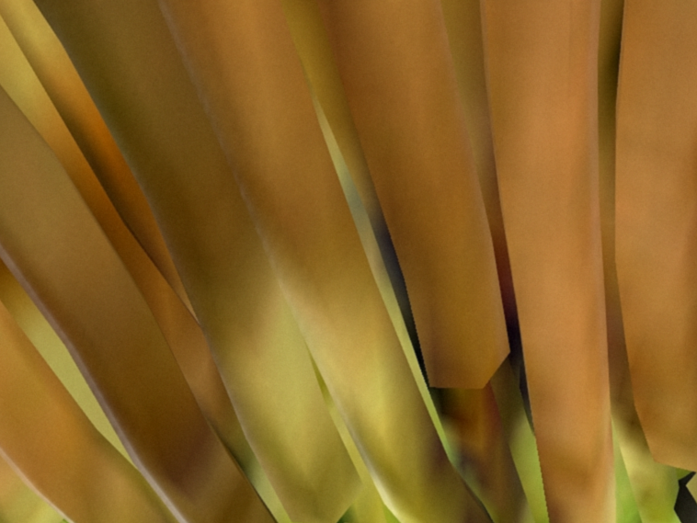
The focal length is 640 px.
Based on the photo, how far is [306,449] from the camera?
0.03 m

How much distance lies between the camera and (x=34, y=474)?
0.03m

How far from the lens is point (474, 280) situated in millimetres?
29

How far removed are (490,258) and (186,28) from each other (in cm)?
1.7

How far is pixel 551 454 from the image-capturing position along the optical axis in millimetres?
39

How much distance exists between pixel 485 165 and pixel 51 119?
2.2cm

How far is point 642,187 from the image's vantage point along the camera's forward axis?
0.03 metres

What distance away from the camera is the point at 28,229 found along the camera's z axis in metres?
0.03

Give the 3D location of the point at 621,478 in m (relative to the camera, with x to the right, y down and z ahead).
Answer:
(0.026, 0.021, 0.061)

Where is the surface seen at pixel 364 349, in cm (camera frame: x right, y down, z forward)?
(0.1, 0.4, 3.1)

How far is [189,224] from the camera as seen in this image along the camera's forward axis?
0.03 meters

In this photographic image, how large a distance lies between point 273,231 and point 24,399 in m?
0.02

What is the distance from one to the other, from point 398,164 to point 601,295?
14mm

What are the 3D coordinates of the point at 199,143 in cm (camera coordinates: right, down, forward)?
(-0.6, -0.5, 2.5)

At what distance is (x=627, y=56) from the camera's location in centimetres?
2.3

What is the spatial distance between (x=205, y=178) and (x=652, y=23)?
0.056ft

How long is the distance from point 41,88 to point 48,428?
0.056ft

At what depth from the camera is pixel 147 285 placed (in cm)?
3.4
